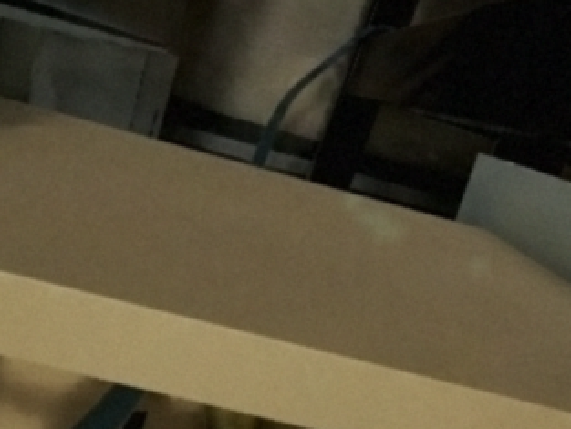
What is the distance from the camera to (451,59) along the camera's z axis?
407 millimetres

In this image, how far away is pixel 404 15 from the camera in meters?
0.724

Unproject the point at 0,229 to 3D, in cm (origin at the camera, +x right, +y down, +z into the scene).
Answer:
(-4.5, 0.2, 7.5)

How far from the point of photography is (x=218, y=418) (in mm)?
196

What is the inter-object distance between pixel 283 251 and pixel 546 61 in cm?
24.8

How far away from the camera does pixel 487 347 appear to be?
0.307 feet

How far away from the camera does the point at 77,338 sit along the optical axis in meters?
0.069

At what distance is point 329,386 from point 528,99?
0.883 ft

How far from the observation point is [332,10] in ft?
2.739

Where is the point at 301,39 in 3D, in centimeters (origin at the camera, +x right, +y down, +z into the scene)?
(2.9, -31.5, 84.4)

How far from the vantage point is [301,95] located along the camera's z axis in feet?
2.868

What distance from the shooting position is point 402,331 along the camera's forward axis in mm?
88

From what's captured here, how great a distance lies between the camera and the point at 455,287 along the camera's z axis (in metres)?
0.121

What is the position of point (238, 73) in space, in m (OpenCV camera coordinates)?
(-0.086, -0.254, 0.850)

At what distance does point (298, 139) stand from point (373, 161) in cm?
14.5
